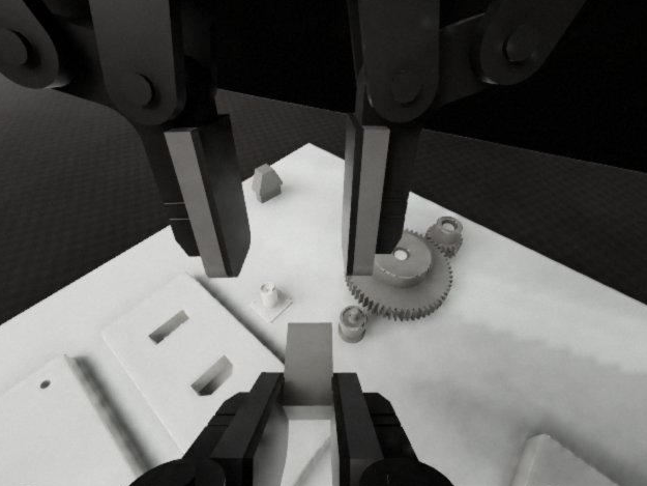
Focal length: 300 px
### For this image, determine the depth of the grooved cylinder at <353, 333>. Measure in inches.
About 5.7 inches

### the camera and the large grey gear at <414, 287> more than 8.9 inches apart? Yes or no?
No

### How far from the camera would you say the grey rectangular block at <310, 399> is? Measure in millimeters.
About 71 millimeters

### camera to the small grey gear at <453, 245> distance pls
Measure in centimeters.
About 18.5 centimeters

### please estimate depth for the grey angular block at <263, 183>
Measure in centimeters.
About 21.3 centimeters

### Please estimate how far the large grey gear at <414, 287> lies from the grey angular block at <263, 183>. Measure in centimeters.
About 12.5 centimeters

